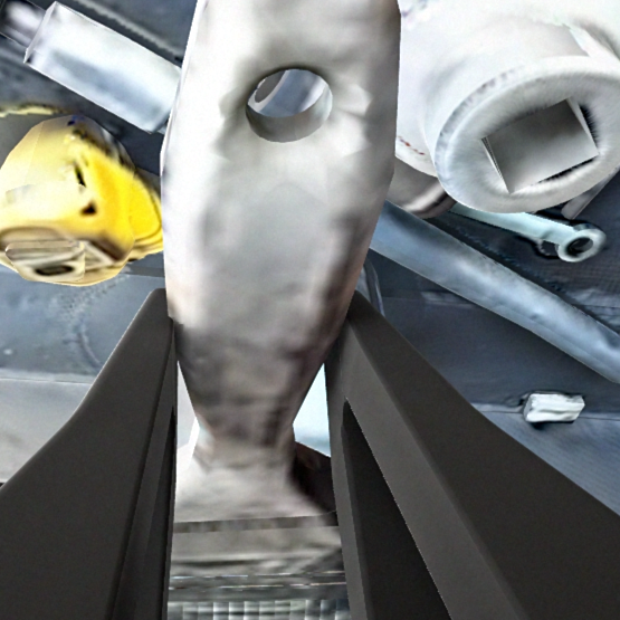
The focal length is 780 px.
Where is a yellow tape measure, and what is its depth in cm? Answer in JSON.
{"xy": [76, 225], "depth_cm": 23.5}
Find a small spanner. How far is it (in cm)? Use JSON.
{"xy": [572, 234], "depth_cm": 28.2}
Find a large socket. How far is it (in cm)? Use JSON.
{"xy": [477, 39], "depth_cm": 16.3}
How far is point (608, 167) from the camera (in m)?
0.169
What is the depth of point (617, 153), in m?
0.166
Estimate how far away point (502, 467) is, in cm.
6.3
